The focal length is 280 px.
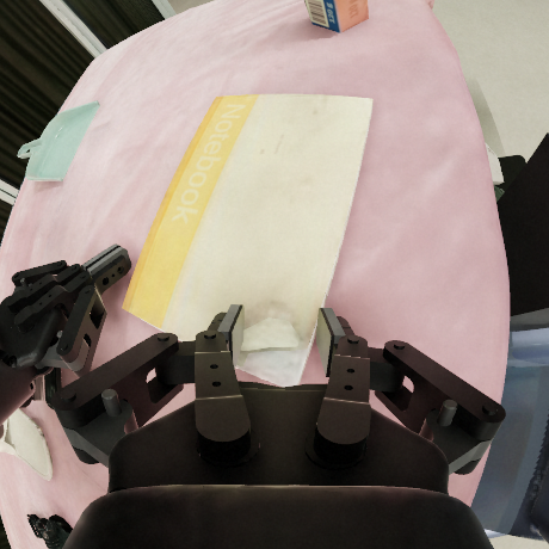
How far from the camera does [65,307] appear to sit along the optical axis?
16.1 cm

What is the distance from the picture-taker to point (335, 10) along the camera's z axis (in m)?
0.188

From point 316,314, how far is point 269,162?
11.2cm

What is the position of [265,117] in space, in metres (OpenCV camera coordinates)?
(-0.008, -0.127, 0.204)

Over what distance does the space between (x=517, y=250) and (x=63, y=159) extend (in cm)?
60.2

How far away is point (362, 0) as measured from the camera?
0.184 m

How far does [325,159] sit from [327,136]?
0.021 metres

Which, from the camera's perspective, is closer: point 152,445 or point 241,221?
point 152,445

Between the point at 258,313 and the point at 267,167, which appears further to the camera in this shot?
the point at 267,167

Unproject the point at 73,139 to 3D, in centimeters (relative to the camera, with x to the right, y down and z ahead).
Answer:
(-32.3, -20.7, 33.1)

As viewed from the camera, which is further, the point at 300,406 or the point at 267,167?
the point at 267,167

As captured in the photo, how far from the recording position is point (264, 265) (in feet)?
0.575

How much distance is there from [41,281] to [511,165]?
0.985 meters

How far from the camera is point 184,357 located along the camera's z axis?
104 millimetres

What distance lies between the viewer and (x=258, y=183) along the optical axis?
191 mm

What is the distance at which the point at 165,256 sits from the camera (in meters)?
0.202

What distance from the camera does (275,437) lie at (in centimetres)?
6.2
